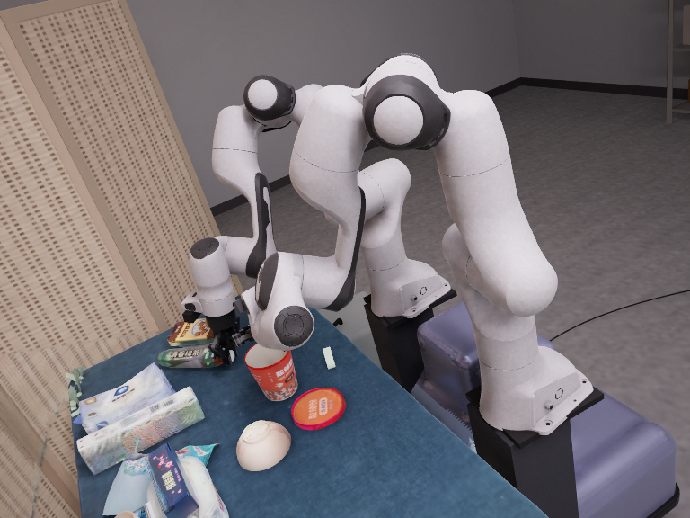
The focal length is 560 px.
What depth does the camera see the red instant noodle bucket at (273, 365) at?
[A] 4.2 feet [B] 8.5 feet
A
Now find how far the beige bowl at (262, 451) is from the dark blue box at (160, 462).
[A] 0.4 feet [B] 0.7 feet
B
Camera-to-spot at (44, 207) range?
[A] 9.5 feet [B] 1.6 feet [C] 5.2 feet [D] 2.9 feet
C
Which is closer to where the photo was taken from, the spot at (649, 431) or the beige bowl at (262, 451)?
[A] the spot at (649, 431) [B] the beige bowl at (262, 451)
B
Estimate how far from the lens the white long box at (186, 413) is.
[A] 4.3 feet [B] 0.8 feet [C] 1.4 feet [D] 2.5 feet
A
